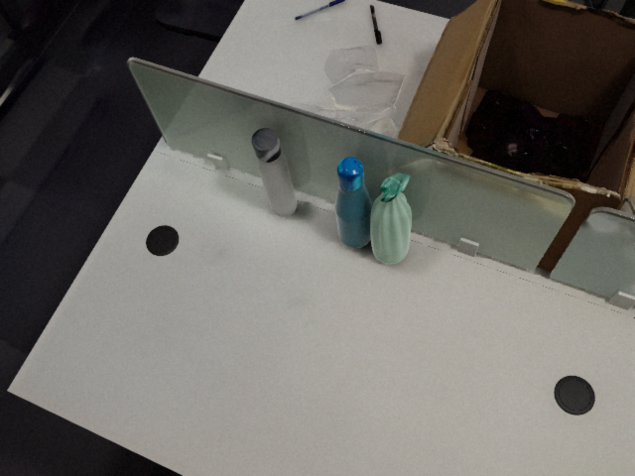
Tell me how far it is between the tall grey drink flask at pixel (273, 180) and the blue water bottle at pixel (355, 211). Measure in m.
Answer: 0.18 meters
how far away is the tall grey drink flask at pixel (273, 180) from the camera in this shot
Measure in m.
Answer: 1.27 meters
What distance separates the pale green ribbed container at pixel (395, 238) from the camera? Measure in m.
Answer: 1.22 meters
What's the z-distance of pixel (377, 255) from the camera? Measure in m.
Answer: 1.32 meters
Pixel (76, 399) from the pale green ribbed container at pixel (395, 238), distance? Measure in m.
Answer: 0.70 meters
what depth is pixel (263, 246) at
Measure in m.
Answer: 1.39 meters
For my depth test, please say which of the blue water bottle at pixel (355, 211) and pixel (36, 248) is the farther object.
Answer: Pixel (36, 248)
